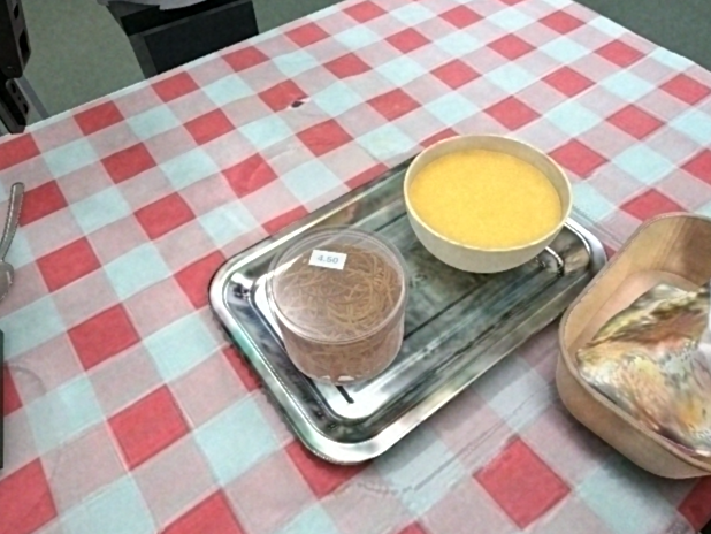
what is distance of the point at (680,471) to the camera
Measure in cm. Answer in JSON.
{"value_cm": 27.2}

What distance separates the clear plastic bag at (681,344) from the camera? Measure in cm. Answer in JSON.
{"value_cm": 27.1}

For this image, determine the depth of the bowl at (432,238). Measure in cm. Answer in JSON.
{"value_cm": 34.4}

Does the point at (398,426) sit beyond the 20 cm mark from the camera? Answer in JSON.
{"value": true}

